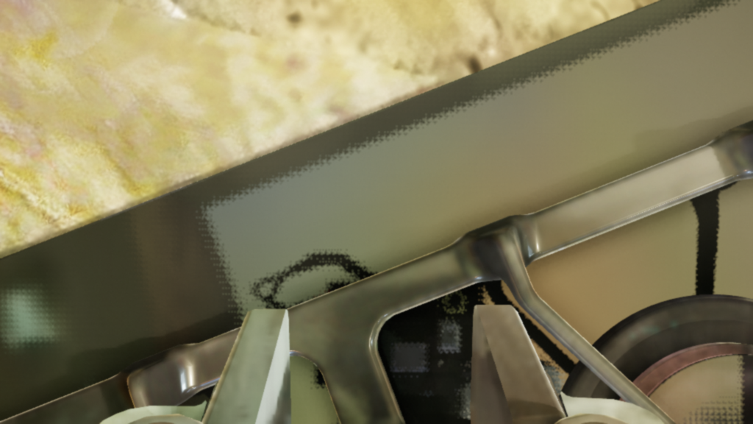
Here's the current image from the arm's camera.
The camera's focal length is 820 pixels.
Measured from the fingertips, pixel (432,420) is 194 mm away.
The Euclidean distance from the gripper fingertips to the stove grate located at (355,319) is 163 mm.
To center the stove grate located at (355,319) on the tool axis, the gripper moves 8 mm to the left and 59 mm down.
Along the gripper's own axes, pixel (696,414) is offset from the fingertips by 110 mm to the right, 87 mm down and 136 mm forward.
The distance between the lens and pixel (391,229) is 324 mm.
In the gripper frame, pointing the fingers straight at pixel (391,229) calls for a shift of 5 mm to the right and 37 mm down.
